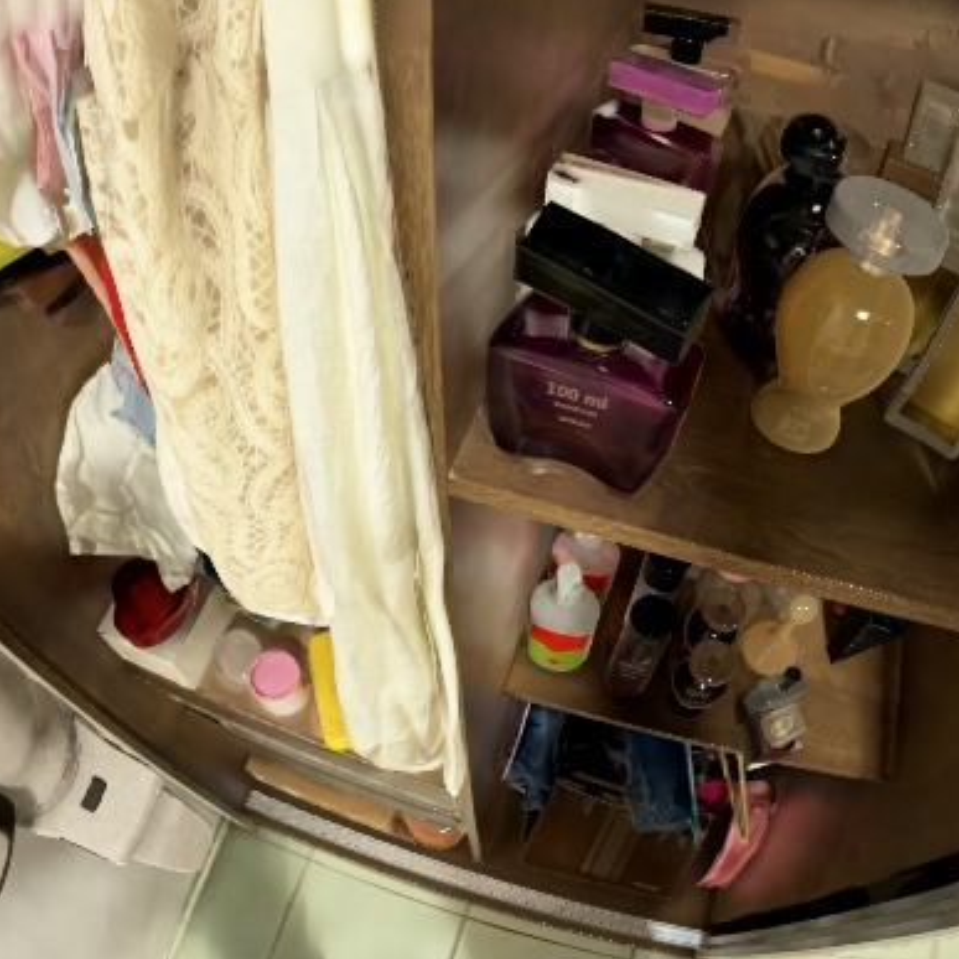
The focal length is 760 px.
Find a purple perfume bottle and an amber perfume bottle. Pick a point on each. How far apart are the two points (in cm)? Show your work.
Purple perfume bottle: at (588, 402), depth ~ 29.6 cm
Amber perfume bottle: at (846, 323), depth ~ 28.4 cm
Offset in the image plane ~ 10.8 cm
Depth offset = 29.6 - 28.4 = 1.2 cm
Straight-line distance = sqrt(offset in the image plane**2 + depth offset**2) = sqrt(10.8**2 + 1.2**2) = 10.9 cm
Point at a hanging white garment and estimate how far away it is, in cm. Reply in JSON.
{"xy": [355, 221], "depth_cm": 20.8}
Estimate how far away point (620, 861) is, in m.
1.32
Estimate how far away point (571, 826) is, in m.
1.31
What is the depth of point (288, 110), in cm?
17.9
